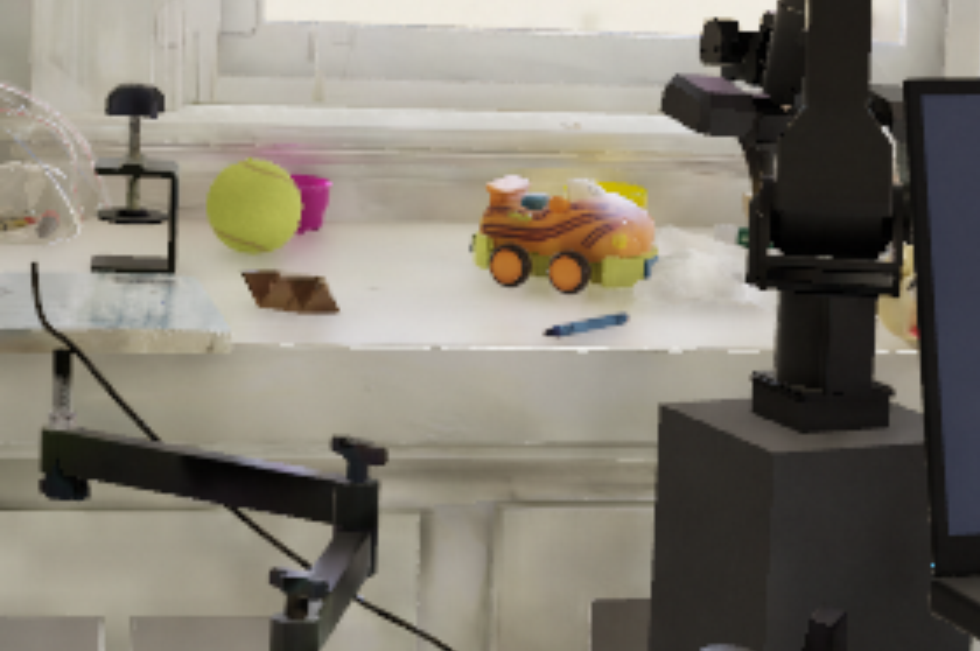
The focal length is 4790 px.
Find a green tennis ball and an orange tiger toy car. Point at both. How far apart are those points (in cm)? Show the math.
Green tennis ball: at (264, 208), depth ≈ 318.7 cm
Orange tiger toy car: at (621, 246), depth ≈ 314.8 cm
Gap in the image plane ≈ 24.3 cm
Depth gap = 318.7 − 314.8 = 3.9 cm
Straight-line distance = √(gap in the image plane² + depth gap²) = √(24.3² + 3.9²) = 24.6 cm
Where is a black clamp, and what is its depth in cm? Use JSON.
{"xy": [148, 99], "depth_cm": 308.9}
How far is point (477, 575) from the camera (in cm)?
302.7
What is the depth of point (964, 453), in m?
2.359
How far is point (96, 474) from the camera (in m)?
2.705
